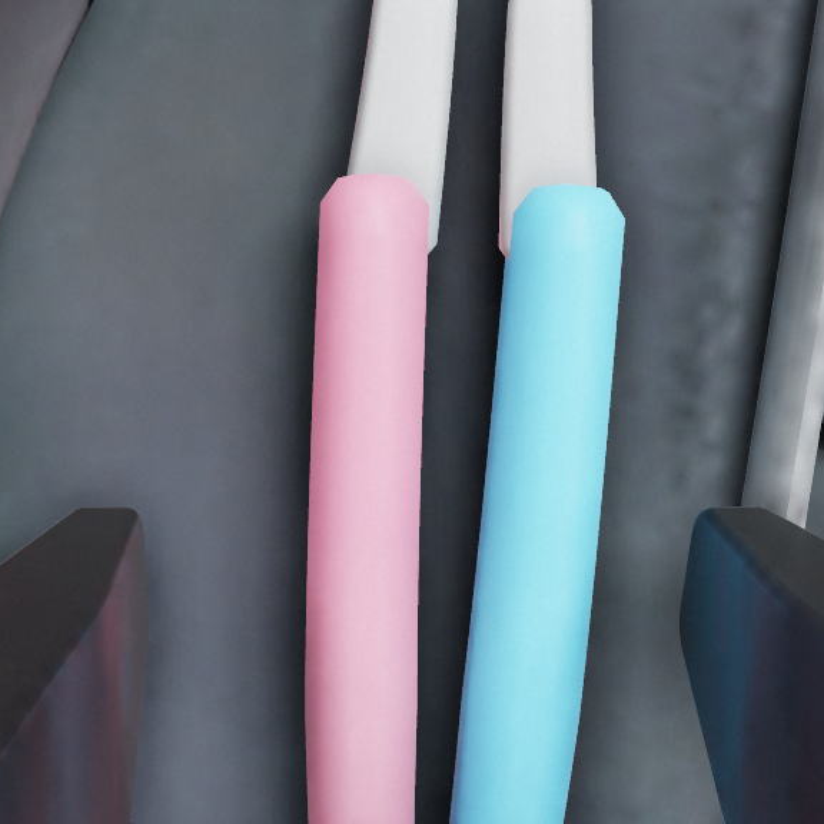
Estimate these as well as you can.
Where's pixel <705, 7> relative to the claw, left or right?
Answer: Right!
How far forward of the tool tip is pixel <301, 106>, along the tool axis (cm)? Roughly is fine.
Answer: 2 cm more.
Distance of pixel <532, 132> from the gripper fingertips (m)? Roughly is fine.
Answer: My estimate: 0.03 m.
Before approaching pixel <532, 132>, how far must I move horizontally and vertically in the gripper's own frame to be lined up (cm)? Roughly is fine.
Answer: Go 1 cm to the right and 3 cm up.
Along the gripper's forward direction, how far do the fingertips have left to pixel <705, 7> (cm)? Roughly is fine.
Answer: 2 cm from the fingertips.
